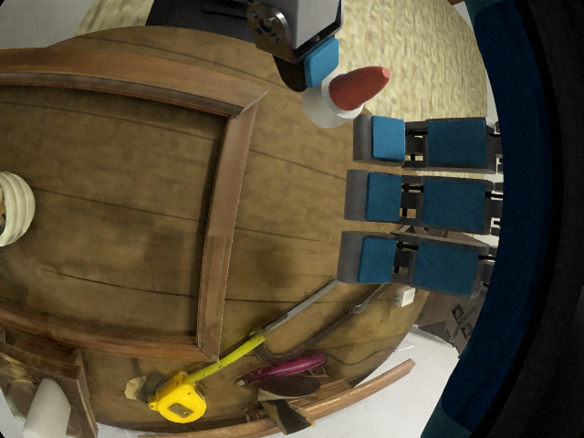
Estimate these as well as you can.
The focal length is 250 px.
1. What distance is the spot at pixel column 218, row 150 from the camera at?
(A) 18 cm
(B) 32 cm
B
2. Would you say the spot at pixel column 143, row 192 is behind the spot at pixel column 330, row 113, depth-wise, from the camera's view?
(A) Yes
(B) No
A
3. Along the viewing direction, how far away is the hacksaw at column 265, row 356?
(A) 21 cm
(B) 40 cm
B
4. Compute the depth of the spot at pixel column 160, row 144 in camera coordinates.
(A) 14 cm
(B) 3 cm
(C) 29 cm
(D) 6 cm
C
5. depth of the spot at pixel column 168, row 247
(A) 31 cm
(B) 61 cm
A
